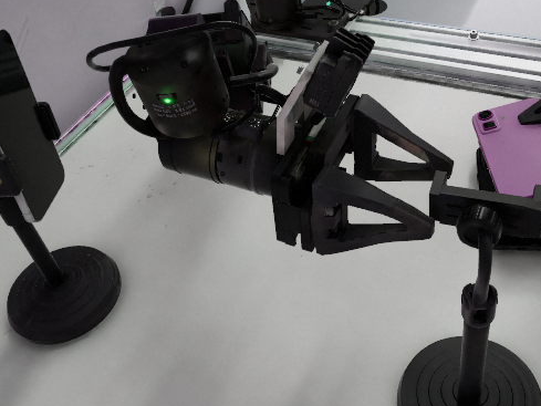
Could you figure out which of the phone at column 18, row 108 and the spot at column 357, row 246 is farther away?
the phone at column 18, row 108
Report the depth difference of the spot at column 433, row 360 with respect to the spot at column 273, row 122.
7.7 cm
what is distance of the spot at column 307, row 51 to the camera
93.9 cm
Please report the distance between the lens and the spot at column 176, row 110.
42.3 cm
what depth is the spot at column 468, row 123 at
76.4 cm
